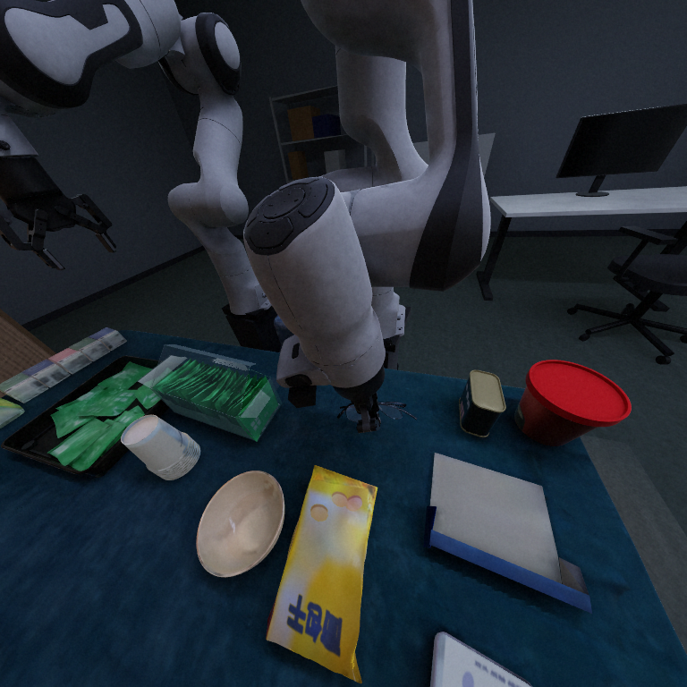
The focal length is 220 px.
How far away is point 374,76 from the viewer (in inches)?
12.92

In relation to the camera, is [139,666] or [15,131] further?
[15,131]

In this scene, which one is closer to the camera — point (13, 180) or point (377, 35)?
point (377, 35)

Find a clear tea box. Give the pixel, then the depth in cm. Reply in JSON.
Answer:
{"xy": [219, 387], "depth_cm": 41.2}

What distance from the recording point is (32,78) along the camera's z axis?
0.994ft

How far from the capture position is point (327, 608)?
0.241 m

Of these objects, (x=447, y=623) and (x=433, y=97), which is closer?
(x=433, y=97)

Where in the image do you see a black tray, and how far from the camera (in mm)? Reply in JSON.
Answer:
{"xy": [29, 441], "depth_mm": 495}

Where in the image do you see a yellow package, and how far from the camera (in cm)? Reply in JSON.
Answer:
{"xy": [341, 525], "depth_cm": 29.1}

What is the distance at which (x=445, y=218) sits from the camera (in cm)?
16.7

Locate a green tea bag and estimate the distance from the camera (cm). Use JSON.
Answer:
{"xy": [118, 382], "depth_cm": 60.5}

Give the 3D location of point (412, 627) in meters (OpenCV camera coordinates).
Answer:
(0.081, 0.333, 0.262)

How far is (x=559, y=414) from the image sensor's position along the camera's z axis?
0.329 m

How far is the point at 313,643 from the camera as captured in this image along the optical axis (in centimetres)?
22.6

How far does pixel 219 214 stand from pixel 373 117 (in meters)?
0.446

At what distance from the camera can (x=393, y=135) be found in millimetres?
368

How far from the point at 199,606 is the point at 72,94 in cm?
74.8

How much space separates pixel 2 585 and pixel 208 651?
1.123ft

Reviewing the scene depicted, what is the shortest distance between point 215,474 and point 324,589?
0.273 metres

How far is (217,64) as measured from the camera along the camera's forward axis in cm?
52.1

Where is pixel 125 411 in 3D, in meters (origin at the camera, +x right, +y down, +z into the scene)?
(-0.509, 0.160, 0.522)

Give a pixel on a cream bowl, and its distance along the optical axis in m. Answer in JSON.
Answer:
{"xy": [222, 534], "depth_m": 0.332}
